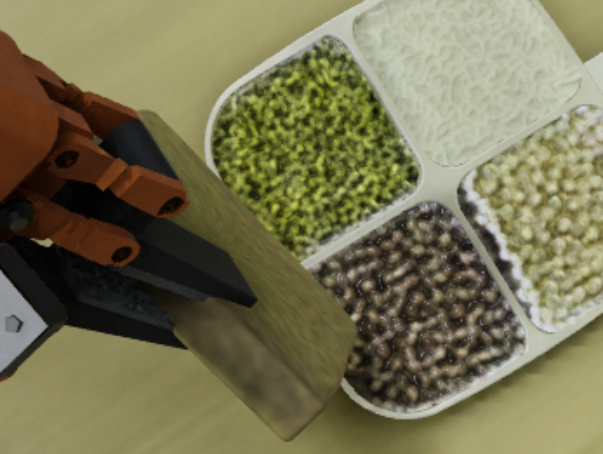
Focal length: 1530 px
Which object has the greater depth, point column 122, row 310 or point column 367, row 294? Return JSON.
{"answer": "point column 367, row 294"}
Tell me how far it is between point column 586, row 174 and point column 438, row 442. Report lengths in centimetres. Return JSON.
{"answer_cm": 12.9}
Determine whether point column 438, row 442 is located at a distance greater than 100 centimetres from the camera. Return JSON.
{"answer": false}
What's the distance from my viewpoint to point column 483, row 72, in centimetres? Return JSON.
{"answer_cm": 64.5}
For this image, determine the depth of point column 438, row 366. Report lengths in centimetres. Return JSON.
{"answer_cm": 62.7}
Distance of point column 122, row 310 relative to point column 367, row 294, in centimetres? Return JSON.
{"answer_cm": 21.4}
